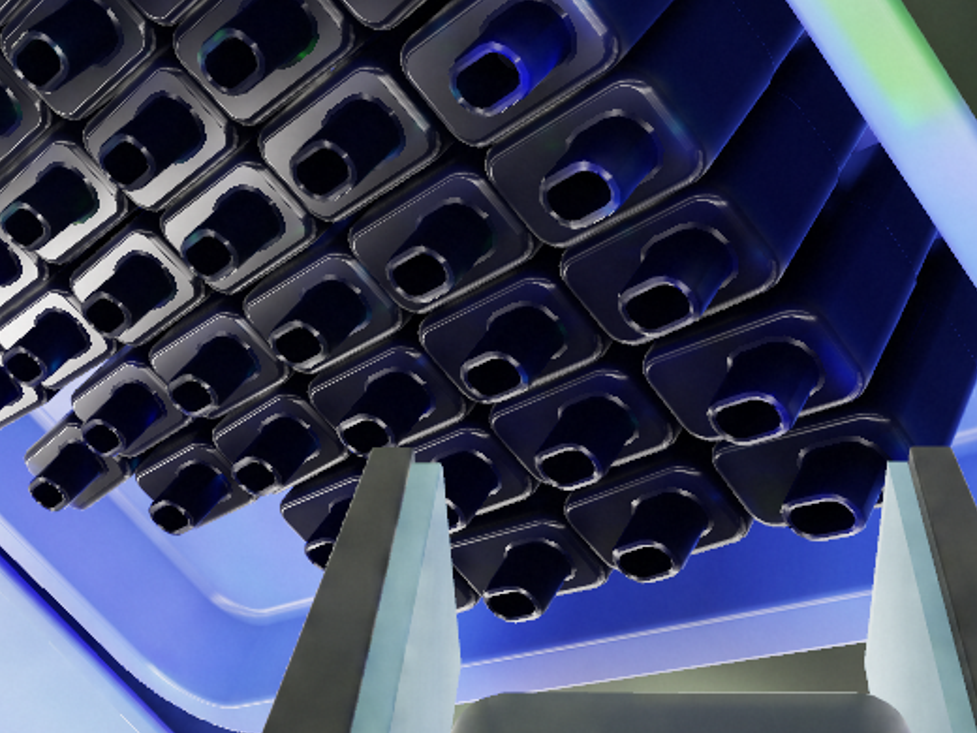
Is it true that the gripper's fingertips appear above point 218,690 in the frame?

Yes.

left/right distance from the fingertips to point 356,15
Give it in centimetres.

Left by 5.2 cm.

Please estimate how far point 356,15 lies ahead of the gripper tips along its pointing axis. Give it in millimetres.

123 mm.

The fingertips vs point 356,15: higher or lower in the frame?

Lower.

